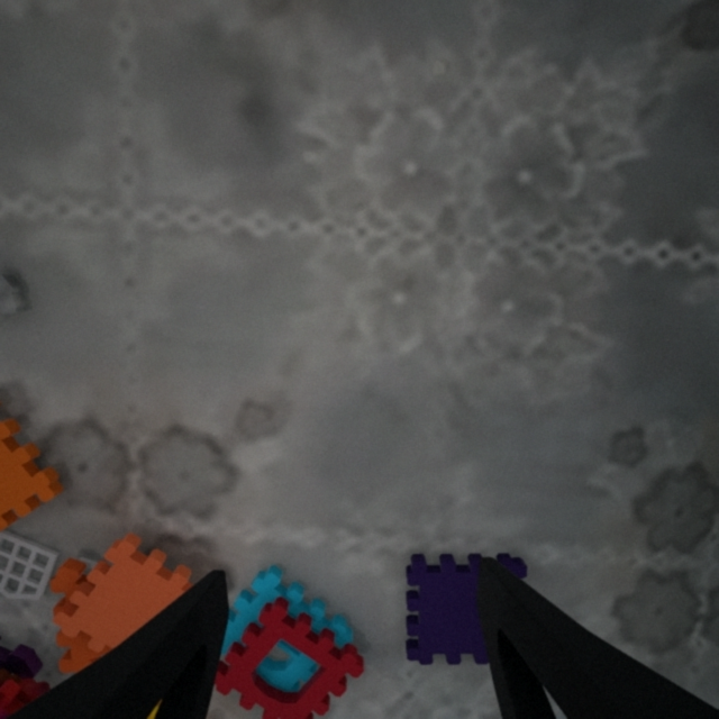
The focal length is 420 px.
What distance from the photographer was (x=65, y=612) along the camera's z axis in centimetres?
15.6

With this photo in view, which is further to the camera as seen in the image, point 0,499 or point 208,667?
point 0,499

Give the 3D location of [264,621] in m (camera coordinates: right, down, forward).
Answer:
(-0.036, 0.101, 0.160)

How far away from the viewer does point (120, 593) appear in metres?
0.156

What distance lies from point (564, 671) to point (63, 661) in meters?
0.196

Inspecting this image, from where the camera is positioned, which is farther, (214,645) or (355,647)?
(355,647)

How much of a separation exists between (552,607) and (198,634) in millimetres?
68

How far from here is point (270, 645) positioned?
162 mm

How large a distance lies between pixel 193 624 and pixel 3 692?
0.145m

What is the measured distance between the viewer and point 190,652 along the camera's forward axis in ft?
0.261

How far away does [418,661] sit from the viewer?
169 mm

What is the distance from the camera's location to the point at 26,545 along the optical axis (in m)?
0.165

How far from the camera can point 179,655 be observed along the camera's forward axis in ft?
0.247

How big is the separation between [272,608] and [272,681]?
0.038m

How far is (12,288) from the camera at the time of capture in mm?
145

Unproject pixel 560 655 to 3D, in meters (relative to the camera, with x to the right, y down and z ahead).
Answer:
(0.030, 0.044, 0.062)
